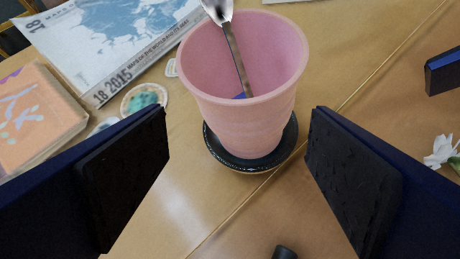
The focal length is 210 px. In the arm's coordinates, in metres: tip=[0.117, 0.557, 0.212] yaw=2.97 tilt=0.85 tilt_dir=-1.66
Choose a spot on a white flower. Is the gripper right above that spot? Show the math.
White flower: pixel (435, 160)
Spot straight below the gripper: (248, 194)
Gap right in the image: about 0.159 m
Gap up in the image: about 0.027 m
Image right, in the arm's axes = (cos(yaw), sin(yaw)) = (cos(2.97), sin(2.97)) = (-0.985, 0.171)
Image up, in the arm's axes = (-sin(yaw), cos(yaw)) = (-0.171, -0.985)
Move = gap right * image right + gap up * image up = 0.159 * (-0.985, 0.171) + 0.027 * (-0.171, -0.985) = (-0.161, 0.001) m
New position = tip + move = (0.117, 0.557) + (-0.161, 0.001) = (-0.044, 0.558) m
Distance to move = sqrt((-0.161)^2 + 0.001^2) = 0.161 m
Lined up (within 0.02 m)? 0.161 >= 0.02, so no
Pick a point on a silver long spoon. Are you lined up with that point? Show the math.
Silver long spoon: pixel (221, 7)
Spot straight below the gripper: (248, 194)
Gap right in the image: about -0.014 m
Gap up in the image: about 0.096 m
Image right, in the arm's axes = (cos(yaw), sin(yaw)) = (cos(2.97), sin(2.97)) = (-0.985, 0.171)
Image up, in the arm's axes = (-sin(yaw), cos(yaw)) = (-0.171, -0.985)
Move = gap right * image right + gap up * image up = -0.014 * (-0.985, 0.171) + 0.096 * (-0.171, -0.985) = (-0.003, -0.097) m
New position = tip + move = (0.117, 0.557) + (-0.003, -0.097) = (0.114, 0.460) m
Distance to move = sqrt((-0.003)^2 + (-0.097)^2) = 0.097 m
Lined up (within 0.02 m)? 0.097 >= 0.02, so no
